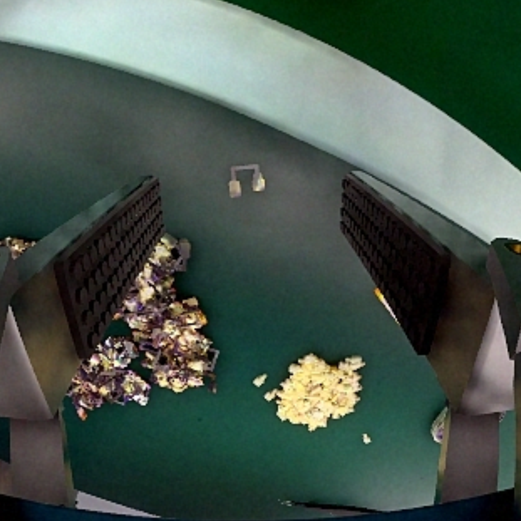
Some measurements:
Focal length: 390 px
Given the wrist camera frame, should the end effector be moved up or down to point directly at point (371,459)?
down
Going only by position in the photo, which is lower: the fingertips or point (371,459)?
point (371,459)
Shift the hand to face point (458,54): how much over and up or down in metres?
right by 0.099 / up by 0.069
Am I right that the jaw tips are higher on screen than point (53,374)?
yes
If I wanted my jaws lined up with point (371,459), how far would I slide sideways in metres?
right by 0.085
